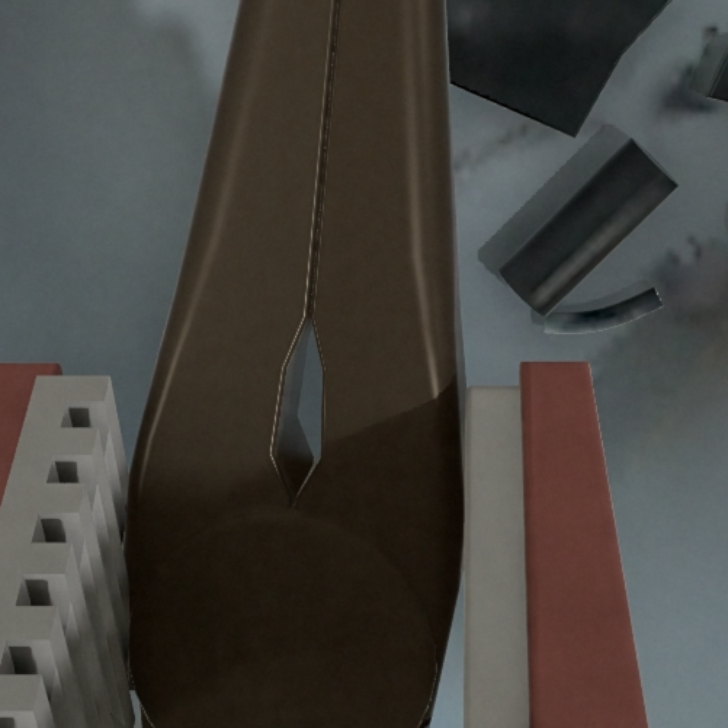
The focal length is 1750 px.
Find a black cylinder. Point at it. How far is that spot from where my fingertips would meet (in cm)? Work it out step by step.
Where the fingertips would meet: at (299, 491), depth: about 10.3 cm
Black cylinder: at (635, 186), depth: about 14.5 cm
Forward = object depth - fingertip depth = 14.5 - 10.3 = 4.2 cm
Right of the fingertips: about 2.4 cm
Down from the fingertips: about -2.1 cm
Total distance = sqrt(forward^2 + right^2 + down^2) = sqrt(4.2^2 + 2.4^2 + (-2.1)^2) = 5.3 cm
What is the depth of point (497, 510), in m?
0.09
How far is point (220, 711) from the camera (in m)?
0.10
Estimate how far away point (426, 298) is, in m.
0.10
